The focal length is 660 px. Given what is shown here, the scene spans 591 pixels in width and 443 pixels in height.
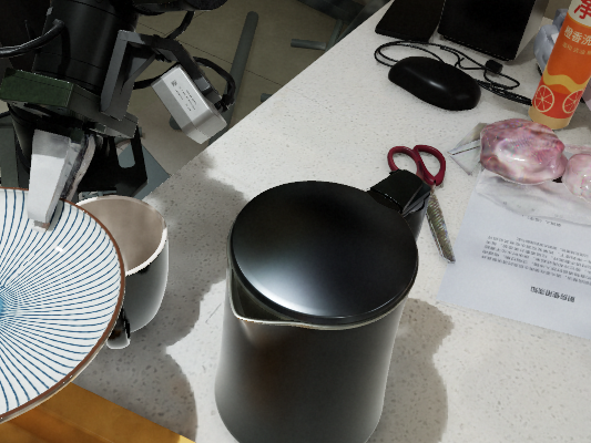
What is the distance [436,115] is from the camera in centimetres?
83.0

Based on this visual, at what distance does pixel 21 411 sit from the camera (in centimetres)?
34.2

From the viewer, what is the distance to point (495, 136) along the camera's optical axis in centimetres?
74.1

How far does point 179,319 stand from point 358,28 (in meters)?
0.570

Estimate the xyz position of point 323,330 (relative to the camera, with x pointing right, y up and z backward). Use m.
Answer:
(0.016, -0.062, -0.376)

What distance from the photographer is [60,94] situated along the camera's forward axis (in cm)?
39.6

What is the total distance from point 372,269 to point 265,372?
0.327ft

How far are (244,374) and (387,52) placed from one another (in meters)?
0.615

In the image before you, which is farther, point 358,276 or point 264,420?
point 264,420

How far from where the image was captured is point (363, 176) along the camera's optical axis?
0.737 metres

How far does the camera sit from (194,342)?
56.8cm

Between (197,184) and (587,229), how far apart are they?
1.378 feet

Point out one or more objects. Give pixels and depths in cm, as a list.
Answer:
- pink plastic package [527,165]: 71.5 cm
- white printed paper [590,278]: 65.2 cm
- black cable [491,64]: 89.5 cm
- black computer mouse [451,94]: 82.4 cm
- orange bottle [583,35]: 73.1 cm
- black kettle [294,336]: 38.5 cm

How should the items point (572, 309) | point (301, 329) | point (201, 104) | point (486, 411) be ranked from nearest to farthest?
point (301, 329) → point (201, 104) → point (486, 411) → point (572, 309)

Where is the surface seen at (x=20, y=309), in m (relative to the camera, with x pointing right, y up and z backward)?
(-0.170, -0.054, -0.409)

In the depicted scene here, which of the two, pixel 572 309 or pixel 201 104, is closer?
pixel 201 104

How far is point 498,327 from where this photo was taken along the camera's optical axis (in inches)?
23.77

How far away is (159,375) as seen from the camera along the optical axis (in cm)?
54.4
